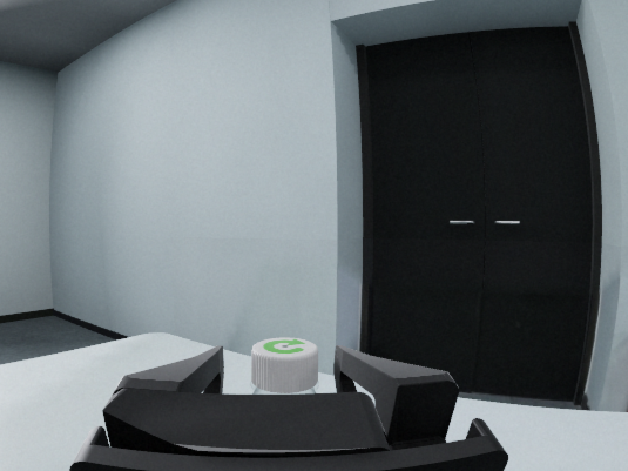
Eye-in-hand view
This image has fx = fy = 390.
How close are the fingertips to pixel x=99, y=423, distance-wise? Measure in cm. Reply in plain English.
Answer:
Pixel x=99, y=423 sits 44.9 centimeters from the gripper's fingertips.
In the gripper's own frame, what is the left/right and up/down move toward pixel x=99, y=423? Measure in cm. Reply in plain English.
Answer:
Move 24.6 centimeters to the left and 27.8 centimeters down.
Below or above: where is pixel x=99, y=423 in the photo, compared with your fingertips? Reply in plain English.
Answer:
Pixel x=99, y=423 appears below the fingertips in the photo.
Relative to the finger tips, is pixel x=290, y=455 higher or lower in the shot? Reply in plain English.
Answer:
In the shot, pixel x=290, y=455 appears lower than the finger tips.
